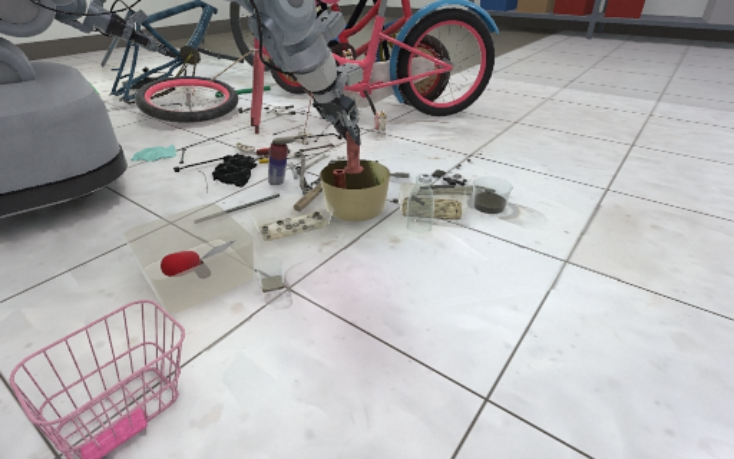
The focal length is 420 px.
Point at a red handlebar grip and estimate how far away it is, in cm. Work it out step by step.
Pixel: (353, 158)
Edges: (353, 140), (353, 173)
Size in pixels = 173 - 140 = 33 px
Actual size ≈ 7.3 cm
Distance from the camera = focal length × actual size / size in pixels = 420 × 7.3 / 33 = 92.9 cm
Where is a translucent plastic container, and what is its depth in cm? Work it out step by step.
Pixel: (211, 235)
Edges: (144, 275), (244, 229)
Size in pixels = √((244 - 144)² + (275 - 229)²) = 110 px
Actual size ≈ 21.3 cm
Distance from the camera = focal length × actual size / size in pixels = 420 × 21.3 / 110 = 81.3 cm
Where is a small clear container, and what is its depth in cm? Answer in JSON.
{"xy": [274, 274], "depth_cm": 73.8}
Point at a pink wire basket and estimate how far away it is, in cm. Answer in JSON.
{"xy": [103, 445], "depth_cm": 50.5}
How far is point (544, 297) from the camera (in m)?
0.740
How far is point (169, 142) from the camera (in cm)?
139.0
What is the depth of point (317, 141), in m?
1.392
